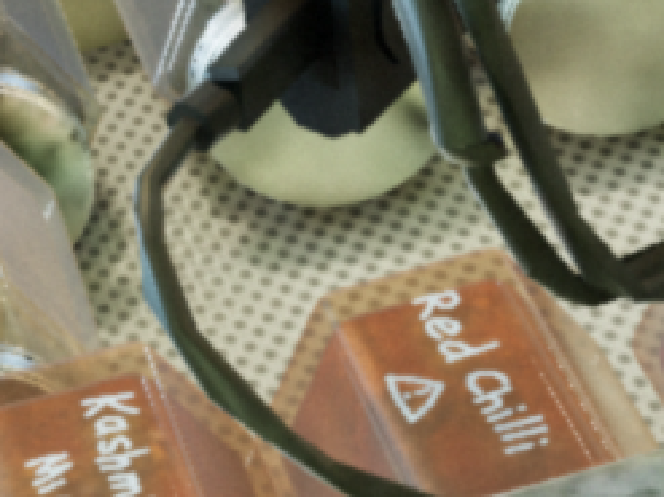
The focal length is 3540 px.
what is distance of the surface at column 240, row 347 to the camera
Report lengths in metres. 0.825 m
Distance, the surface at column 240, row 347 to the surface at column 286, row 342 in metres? 0.011 m
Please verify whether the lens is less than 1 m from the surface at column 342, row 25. yes
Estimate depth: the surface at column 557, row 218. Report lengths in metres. 0.524 m
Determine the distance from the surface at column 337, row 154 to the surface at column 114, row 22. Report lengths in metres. 0.106 m
